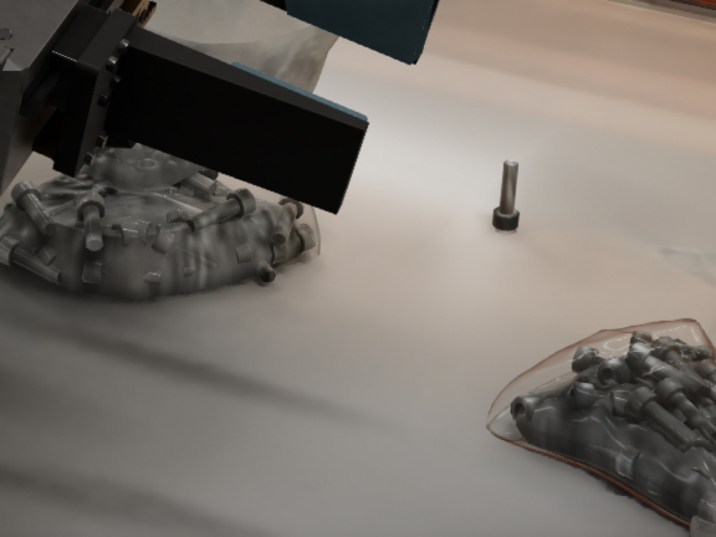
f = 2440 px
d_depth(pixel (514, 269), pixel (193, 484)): 13.2 centimeters
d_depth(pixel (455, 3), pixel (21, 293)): 25.3 centimeters
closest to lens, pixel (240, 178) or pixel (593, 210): pixel (240, 178)
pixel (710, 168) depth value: 94.8 centimeters
